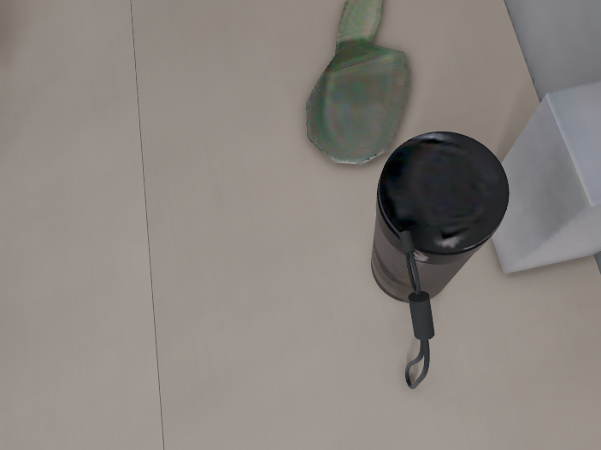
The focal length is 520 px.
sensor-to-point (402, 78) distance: 0.524 metres.
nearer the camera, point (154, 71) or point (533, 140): Point (533, 140).
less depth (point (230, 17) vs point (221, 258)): Point (221, 258).
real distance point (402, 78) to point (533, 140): 0.210 metres.
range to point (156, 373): 0.469 metres.
